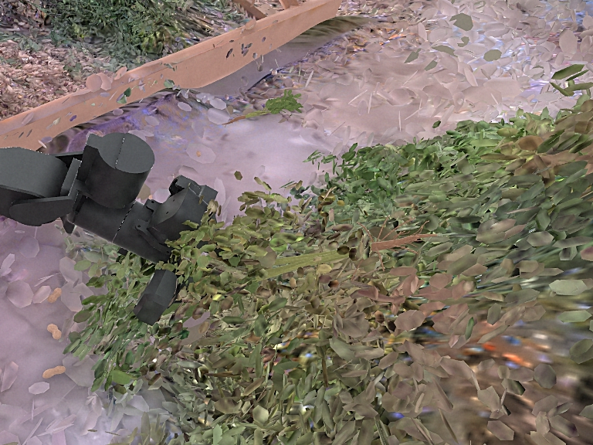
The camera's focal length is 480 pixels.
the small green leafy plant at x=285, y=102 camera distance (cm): 129.7
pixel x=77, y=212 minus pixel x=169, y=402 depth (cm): -21.3
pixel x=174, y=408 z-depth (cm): 73.5
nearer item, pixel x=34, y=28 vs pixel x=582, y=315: pixel x=582, y=315
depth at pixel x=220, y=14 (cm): 150.7
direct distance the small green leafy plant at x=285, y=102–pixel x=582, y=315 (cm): 98.2
